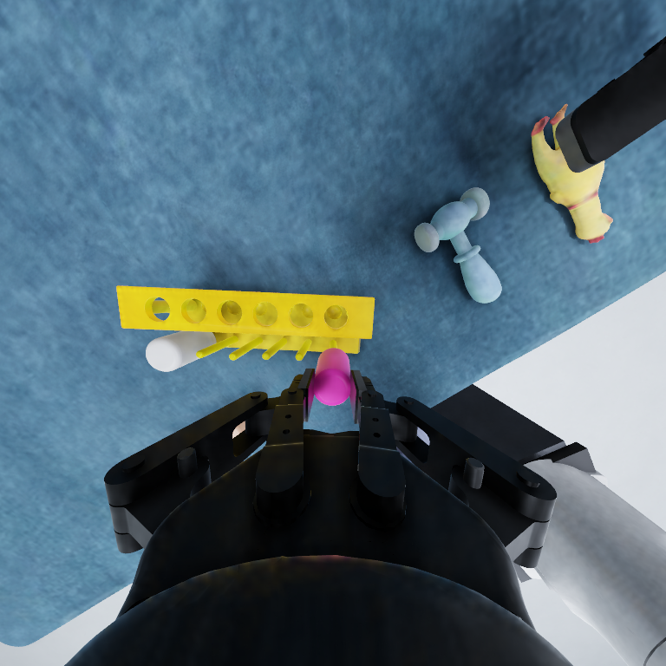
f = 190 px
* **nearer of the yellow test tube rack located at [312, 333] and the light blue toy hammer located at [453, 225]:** The yellow test tube rack
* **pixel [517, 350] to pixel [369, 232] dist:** 25.7cm
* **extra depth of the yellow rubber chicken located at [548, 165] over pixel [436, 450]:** 13.5cm
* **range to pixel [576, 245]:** 24.4cm
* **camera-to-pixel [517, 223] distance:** 24.0cm
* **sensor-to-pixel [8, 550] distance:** 33.9cm
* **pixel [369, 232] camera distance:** 24.2cm
